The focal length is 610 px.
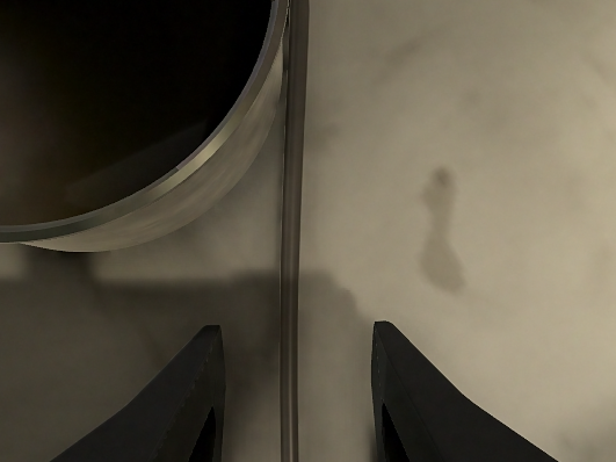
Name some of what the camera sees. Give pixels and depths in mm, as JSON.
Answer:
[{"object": "long thin metal rod", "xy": [302, 2], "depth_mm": 133}]

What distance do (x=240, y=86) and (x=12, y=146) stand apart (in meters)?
0.04

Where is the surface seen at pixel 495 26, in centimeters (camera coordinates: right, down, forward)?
(4.3, -4.6, 13.8)

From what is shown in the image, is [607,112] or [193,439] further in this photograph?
[607,112]

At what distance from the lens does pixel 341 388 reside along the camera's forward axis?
0.13 metres

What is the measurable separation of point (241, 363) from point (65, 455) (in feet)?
0.20

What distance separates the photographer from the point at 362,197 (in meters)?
0.13

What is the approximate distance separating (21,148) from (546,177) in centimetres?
10.8

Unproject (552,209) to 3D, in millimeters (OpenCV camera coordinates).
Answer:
(53, -5, 132)

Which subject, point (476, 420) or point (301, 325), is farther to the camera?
point (301, 325)

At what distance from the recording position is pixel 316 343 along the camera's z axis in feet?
0.42

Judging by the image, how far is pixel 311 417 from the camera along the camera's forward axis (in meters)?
0.12

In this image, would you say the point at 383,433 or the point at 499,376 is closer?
the point at 383,433

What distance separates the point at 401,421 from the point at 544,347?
0.182 ft

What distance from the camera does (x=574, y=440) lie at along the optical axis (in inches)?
4.92

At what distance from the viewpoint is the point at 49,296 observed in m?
0.13

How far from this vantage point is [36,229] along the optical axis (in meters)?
0.09

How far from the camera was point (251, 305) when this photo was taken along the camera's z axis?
0.13 meters
